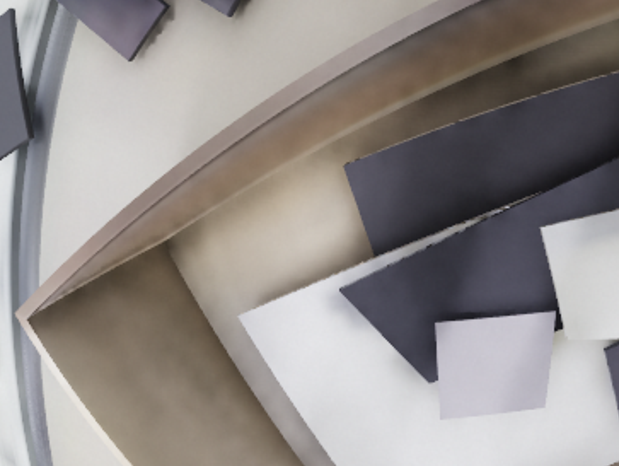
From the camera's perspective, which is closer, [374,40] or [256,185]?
[374,40]

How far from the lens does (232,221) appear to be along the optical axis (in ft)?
0.536

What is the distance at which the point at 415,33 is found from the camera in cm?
6.6

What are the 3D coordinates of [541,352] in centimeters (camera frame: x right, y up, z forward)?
(7.3, -3.7, 13.1)

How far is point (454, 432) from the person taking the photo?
149mm

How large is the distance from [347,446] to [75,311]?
0.107 meters

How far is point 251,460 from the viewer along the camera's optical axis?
146 mm

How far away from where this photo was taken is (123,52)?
158mm

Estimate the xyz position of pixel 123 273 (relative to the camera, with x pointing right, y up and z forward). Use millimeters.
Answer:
(-59, -11, 139)

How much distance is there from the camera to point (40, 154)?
0.186 metres

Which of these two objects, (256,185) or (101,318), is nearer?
(101,318)

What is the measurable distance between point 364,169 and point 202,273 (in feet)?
0.240

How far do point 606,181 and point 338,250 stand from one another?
0.089 m

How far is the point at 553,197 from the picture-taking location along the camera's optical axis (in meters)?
0.120

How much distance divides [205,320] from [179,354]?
28 mm

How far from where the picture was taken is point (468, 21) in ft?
0.237

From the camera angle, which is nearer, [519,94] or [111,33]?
[519,94]
